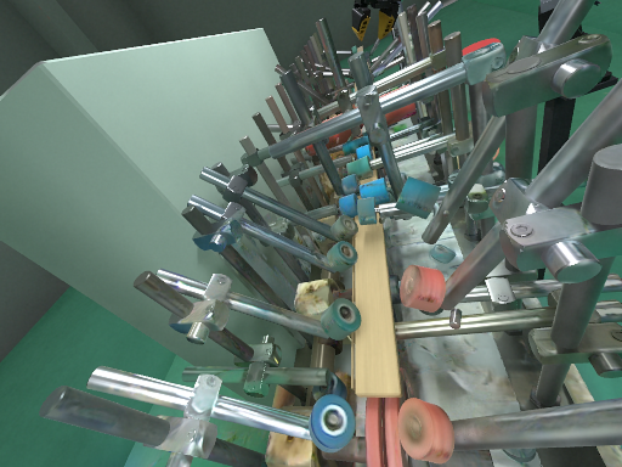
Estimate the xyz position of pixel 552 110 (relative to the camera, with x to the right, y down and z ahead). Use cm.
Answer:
(60.1, -30.7, 65.0)

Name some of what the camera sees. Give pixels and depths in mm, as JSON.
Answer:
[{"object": "tan wooden board", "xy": [375, 328], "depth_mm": 370}]

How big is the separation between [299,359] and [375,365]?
0.40 m

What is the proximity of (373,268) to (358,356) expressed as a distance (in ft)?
0.48

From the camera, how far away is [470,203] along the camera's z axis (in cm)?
41.0

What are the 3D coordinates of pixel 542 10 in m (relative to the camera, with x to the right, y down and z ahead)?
(0.473, -0.456, 0.533)

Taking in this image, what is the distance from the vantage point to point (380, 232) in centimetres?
49.3

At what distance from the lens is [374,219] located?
46.2 centimetres

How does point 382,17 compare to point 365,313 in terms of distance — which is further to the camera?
point 382,17

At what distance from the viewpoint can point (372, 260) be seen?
0.46 meters

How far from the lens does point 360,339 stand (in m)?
0.37

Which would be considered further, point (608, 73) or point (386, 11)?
point (386, 11)

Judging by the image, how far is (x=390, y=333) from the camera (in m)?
0.36

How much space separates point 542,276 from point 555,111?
0.72 metres

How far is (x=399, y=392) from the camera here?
1.002 ft

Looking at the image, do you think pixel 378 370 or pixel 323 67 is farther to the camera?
pixel 323 67

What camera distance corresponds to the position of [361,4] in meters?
0.65

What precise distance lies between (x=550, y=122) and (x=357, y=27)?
1.818 feet
